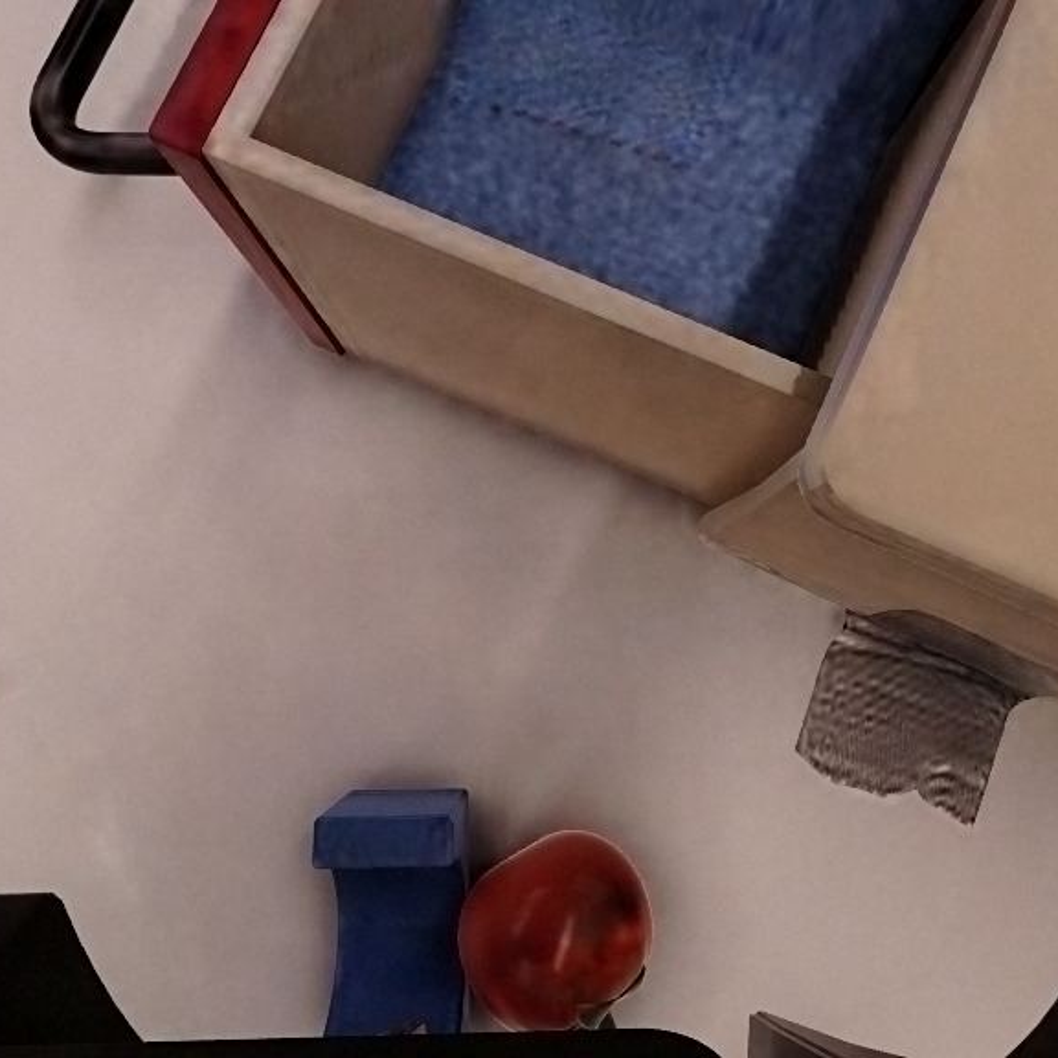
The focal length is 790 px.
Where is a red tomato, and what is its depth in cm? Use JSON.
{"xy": [533, 941], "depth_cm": 15.4}
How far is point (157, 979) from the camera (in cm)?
19.0
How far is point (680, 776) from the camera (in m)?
0.20
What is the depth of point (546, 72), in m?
0.17
